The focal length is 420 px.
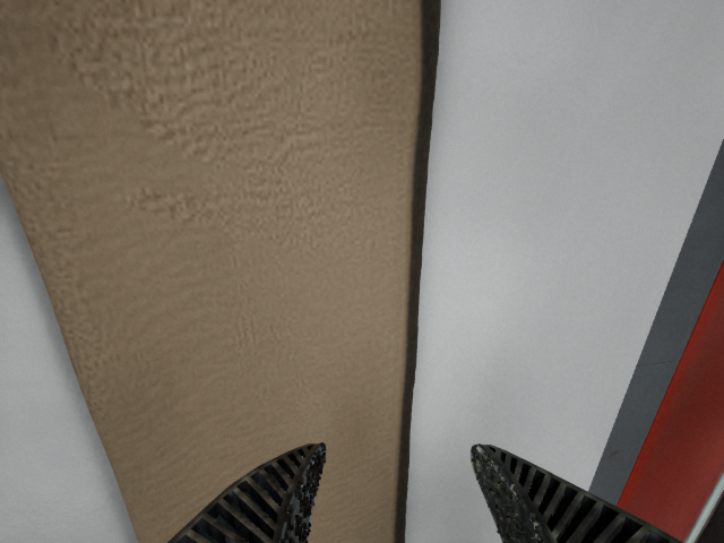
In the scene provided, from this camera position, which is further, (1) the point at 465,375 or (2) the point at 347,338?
(1) the point at 465,375

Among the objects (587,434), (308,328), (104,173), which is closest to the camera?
(104,173)

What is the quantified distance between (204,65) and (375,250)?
107 mm

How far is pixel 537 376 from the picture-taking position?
0.304 m

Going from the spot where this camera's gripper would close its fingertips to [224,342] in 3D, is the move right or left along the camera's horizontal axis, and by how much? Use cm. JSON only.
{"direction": "left", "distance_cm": 7.9}

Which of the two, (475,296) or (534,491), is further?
(475,296)

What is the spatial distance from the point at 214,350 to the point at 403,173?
0.127 metres

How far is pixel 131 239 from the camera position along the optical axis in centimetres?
17.6

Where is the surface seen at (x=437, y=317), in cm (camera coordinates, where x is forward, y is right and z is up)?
(25.4, 4.5, -2.8)

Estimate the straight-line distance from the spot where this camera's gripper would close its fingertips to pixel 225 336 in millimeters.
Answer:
119

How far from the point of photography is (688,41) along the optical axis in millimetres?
232

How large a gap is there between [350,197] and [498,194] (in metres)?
0.090

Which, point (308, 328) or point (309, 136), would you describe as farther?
point (308, 328)

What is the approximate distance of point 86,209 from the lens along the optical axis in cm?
16.4

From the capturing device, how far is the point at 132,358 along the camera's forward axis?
0.190 metres

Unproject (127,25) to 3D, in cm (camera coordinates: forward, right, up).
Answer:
(14.2, -7.9, 8.3)

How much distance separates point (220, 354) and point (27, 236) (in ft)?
0.306

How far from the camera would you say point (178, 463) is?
0.220 metres

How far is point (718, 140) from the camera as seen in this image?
0.878ft

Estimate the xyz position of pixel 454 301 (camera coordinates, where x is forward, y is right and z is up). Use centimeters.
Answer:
(25.3, 5.6, -1.8)

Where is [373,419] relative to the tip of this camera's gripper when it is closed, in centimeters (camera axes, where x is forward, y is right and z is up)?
(13.7, -0.3, -4.4)

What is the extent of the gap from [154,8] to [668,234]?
321mm

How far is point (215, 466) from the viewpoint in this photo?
0.235 meters

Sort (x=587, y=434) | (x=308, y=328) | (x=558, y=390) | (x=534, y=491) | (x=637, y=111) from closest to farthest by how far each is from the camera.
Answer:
(x=534, y=491)
(x=308, y=328)
(x=637, y=111)
(x=558, y=390)
(x=587, y=434)

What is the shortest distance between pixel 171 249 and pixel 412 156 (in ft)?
0.384

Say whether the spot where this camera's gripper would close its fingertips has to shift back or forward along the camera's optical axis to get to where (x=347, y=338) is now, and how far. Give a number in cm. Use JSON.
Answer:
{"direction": "forward", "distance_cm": 10.7}

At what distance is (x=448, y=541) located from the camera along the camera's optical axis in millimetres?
352
